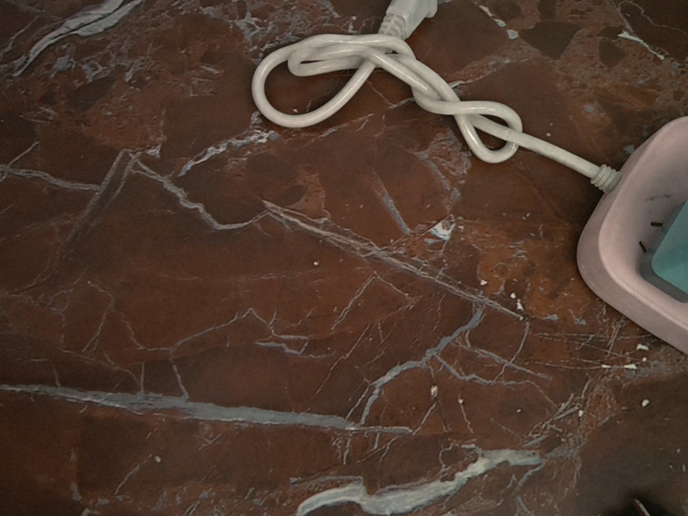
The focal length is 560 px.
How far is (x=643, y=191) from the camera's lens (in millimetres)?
251

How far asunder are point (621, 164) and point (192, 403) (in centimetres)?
24.6

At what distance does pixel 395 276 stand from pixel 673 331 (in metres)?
0.13

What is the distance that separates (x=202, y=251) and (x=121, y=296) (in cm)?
4.6

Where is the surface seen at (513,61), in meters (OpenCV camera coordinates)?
(0.092, -0.107, 0.303)

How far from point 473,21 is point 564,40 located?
0.167 feet

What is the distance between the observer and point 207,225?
284mm

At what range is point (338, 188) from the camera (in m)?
0.29

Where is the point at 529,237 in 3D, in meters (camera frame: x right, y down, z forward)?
(0.093, -0.010, 0.279)

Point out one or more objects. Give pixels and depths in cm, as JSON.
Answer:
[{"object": "knotted white cord", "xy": [402, 63], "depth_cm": 27.8}]

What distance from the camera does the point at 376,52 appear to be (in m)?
0.27

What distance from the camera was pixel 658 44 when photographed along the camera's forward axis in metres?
0.30

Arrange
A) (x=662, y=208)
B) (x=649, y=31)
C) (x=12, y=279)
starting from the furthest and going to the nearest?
1. (x=649, y=31)
2. (x=12, y=279)
3. (x=662, y=208)

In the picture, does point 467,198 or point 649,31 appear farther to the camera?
point 649,31

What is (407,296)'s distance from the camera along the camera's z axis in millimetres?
273

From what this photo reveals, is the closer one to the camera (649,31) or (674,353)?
(674,353)

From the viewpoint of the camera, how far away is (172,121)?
298 millimetres

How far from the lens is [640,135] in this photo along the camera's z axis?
29.1 centimetres
